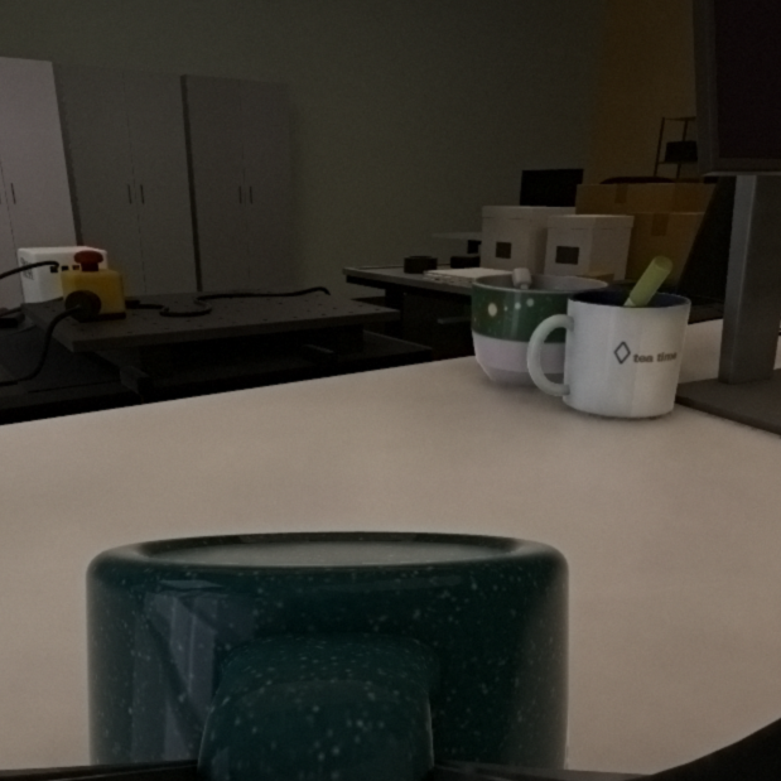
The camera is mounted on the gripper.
How wide is the white mug @ (641, 366)? In cm, please.
12.5
Depth of the white mug @ (641, 366) from the viewer? In cm, please.
58.6
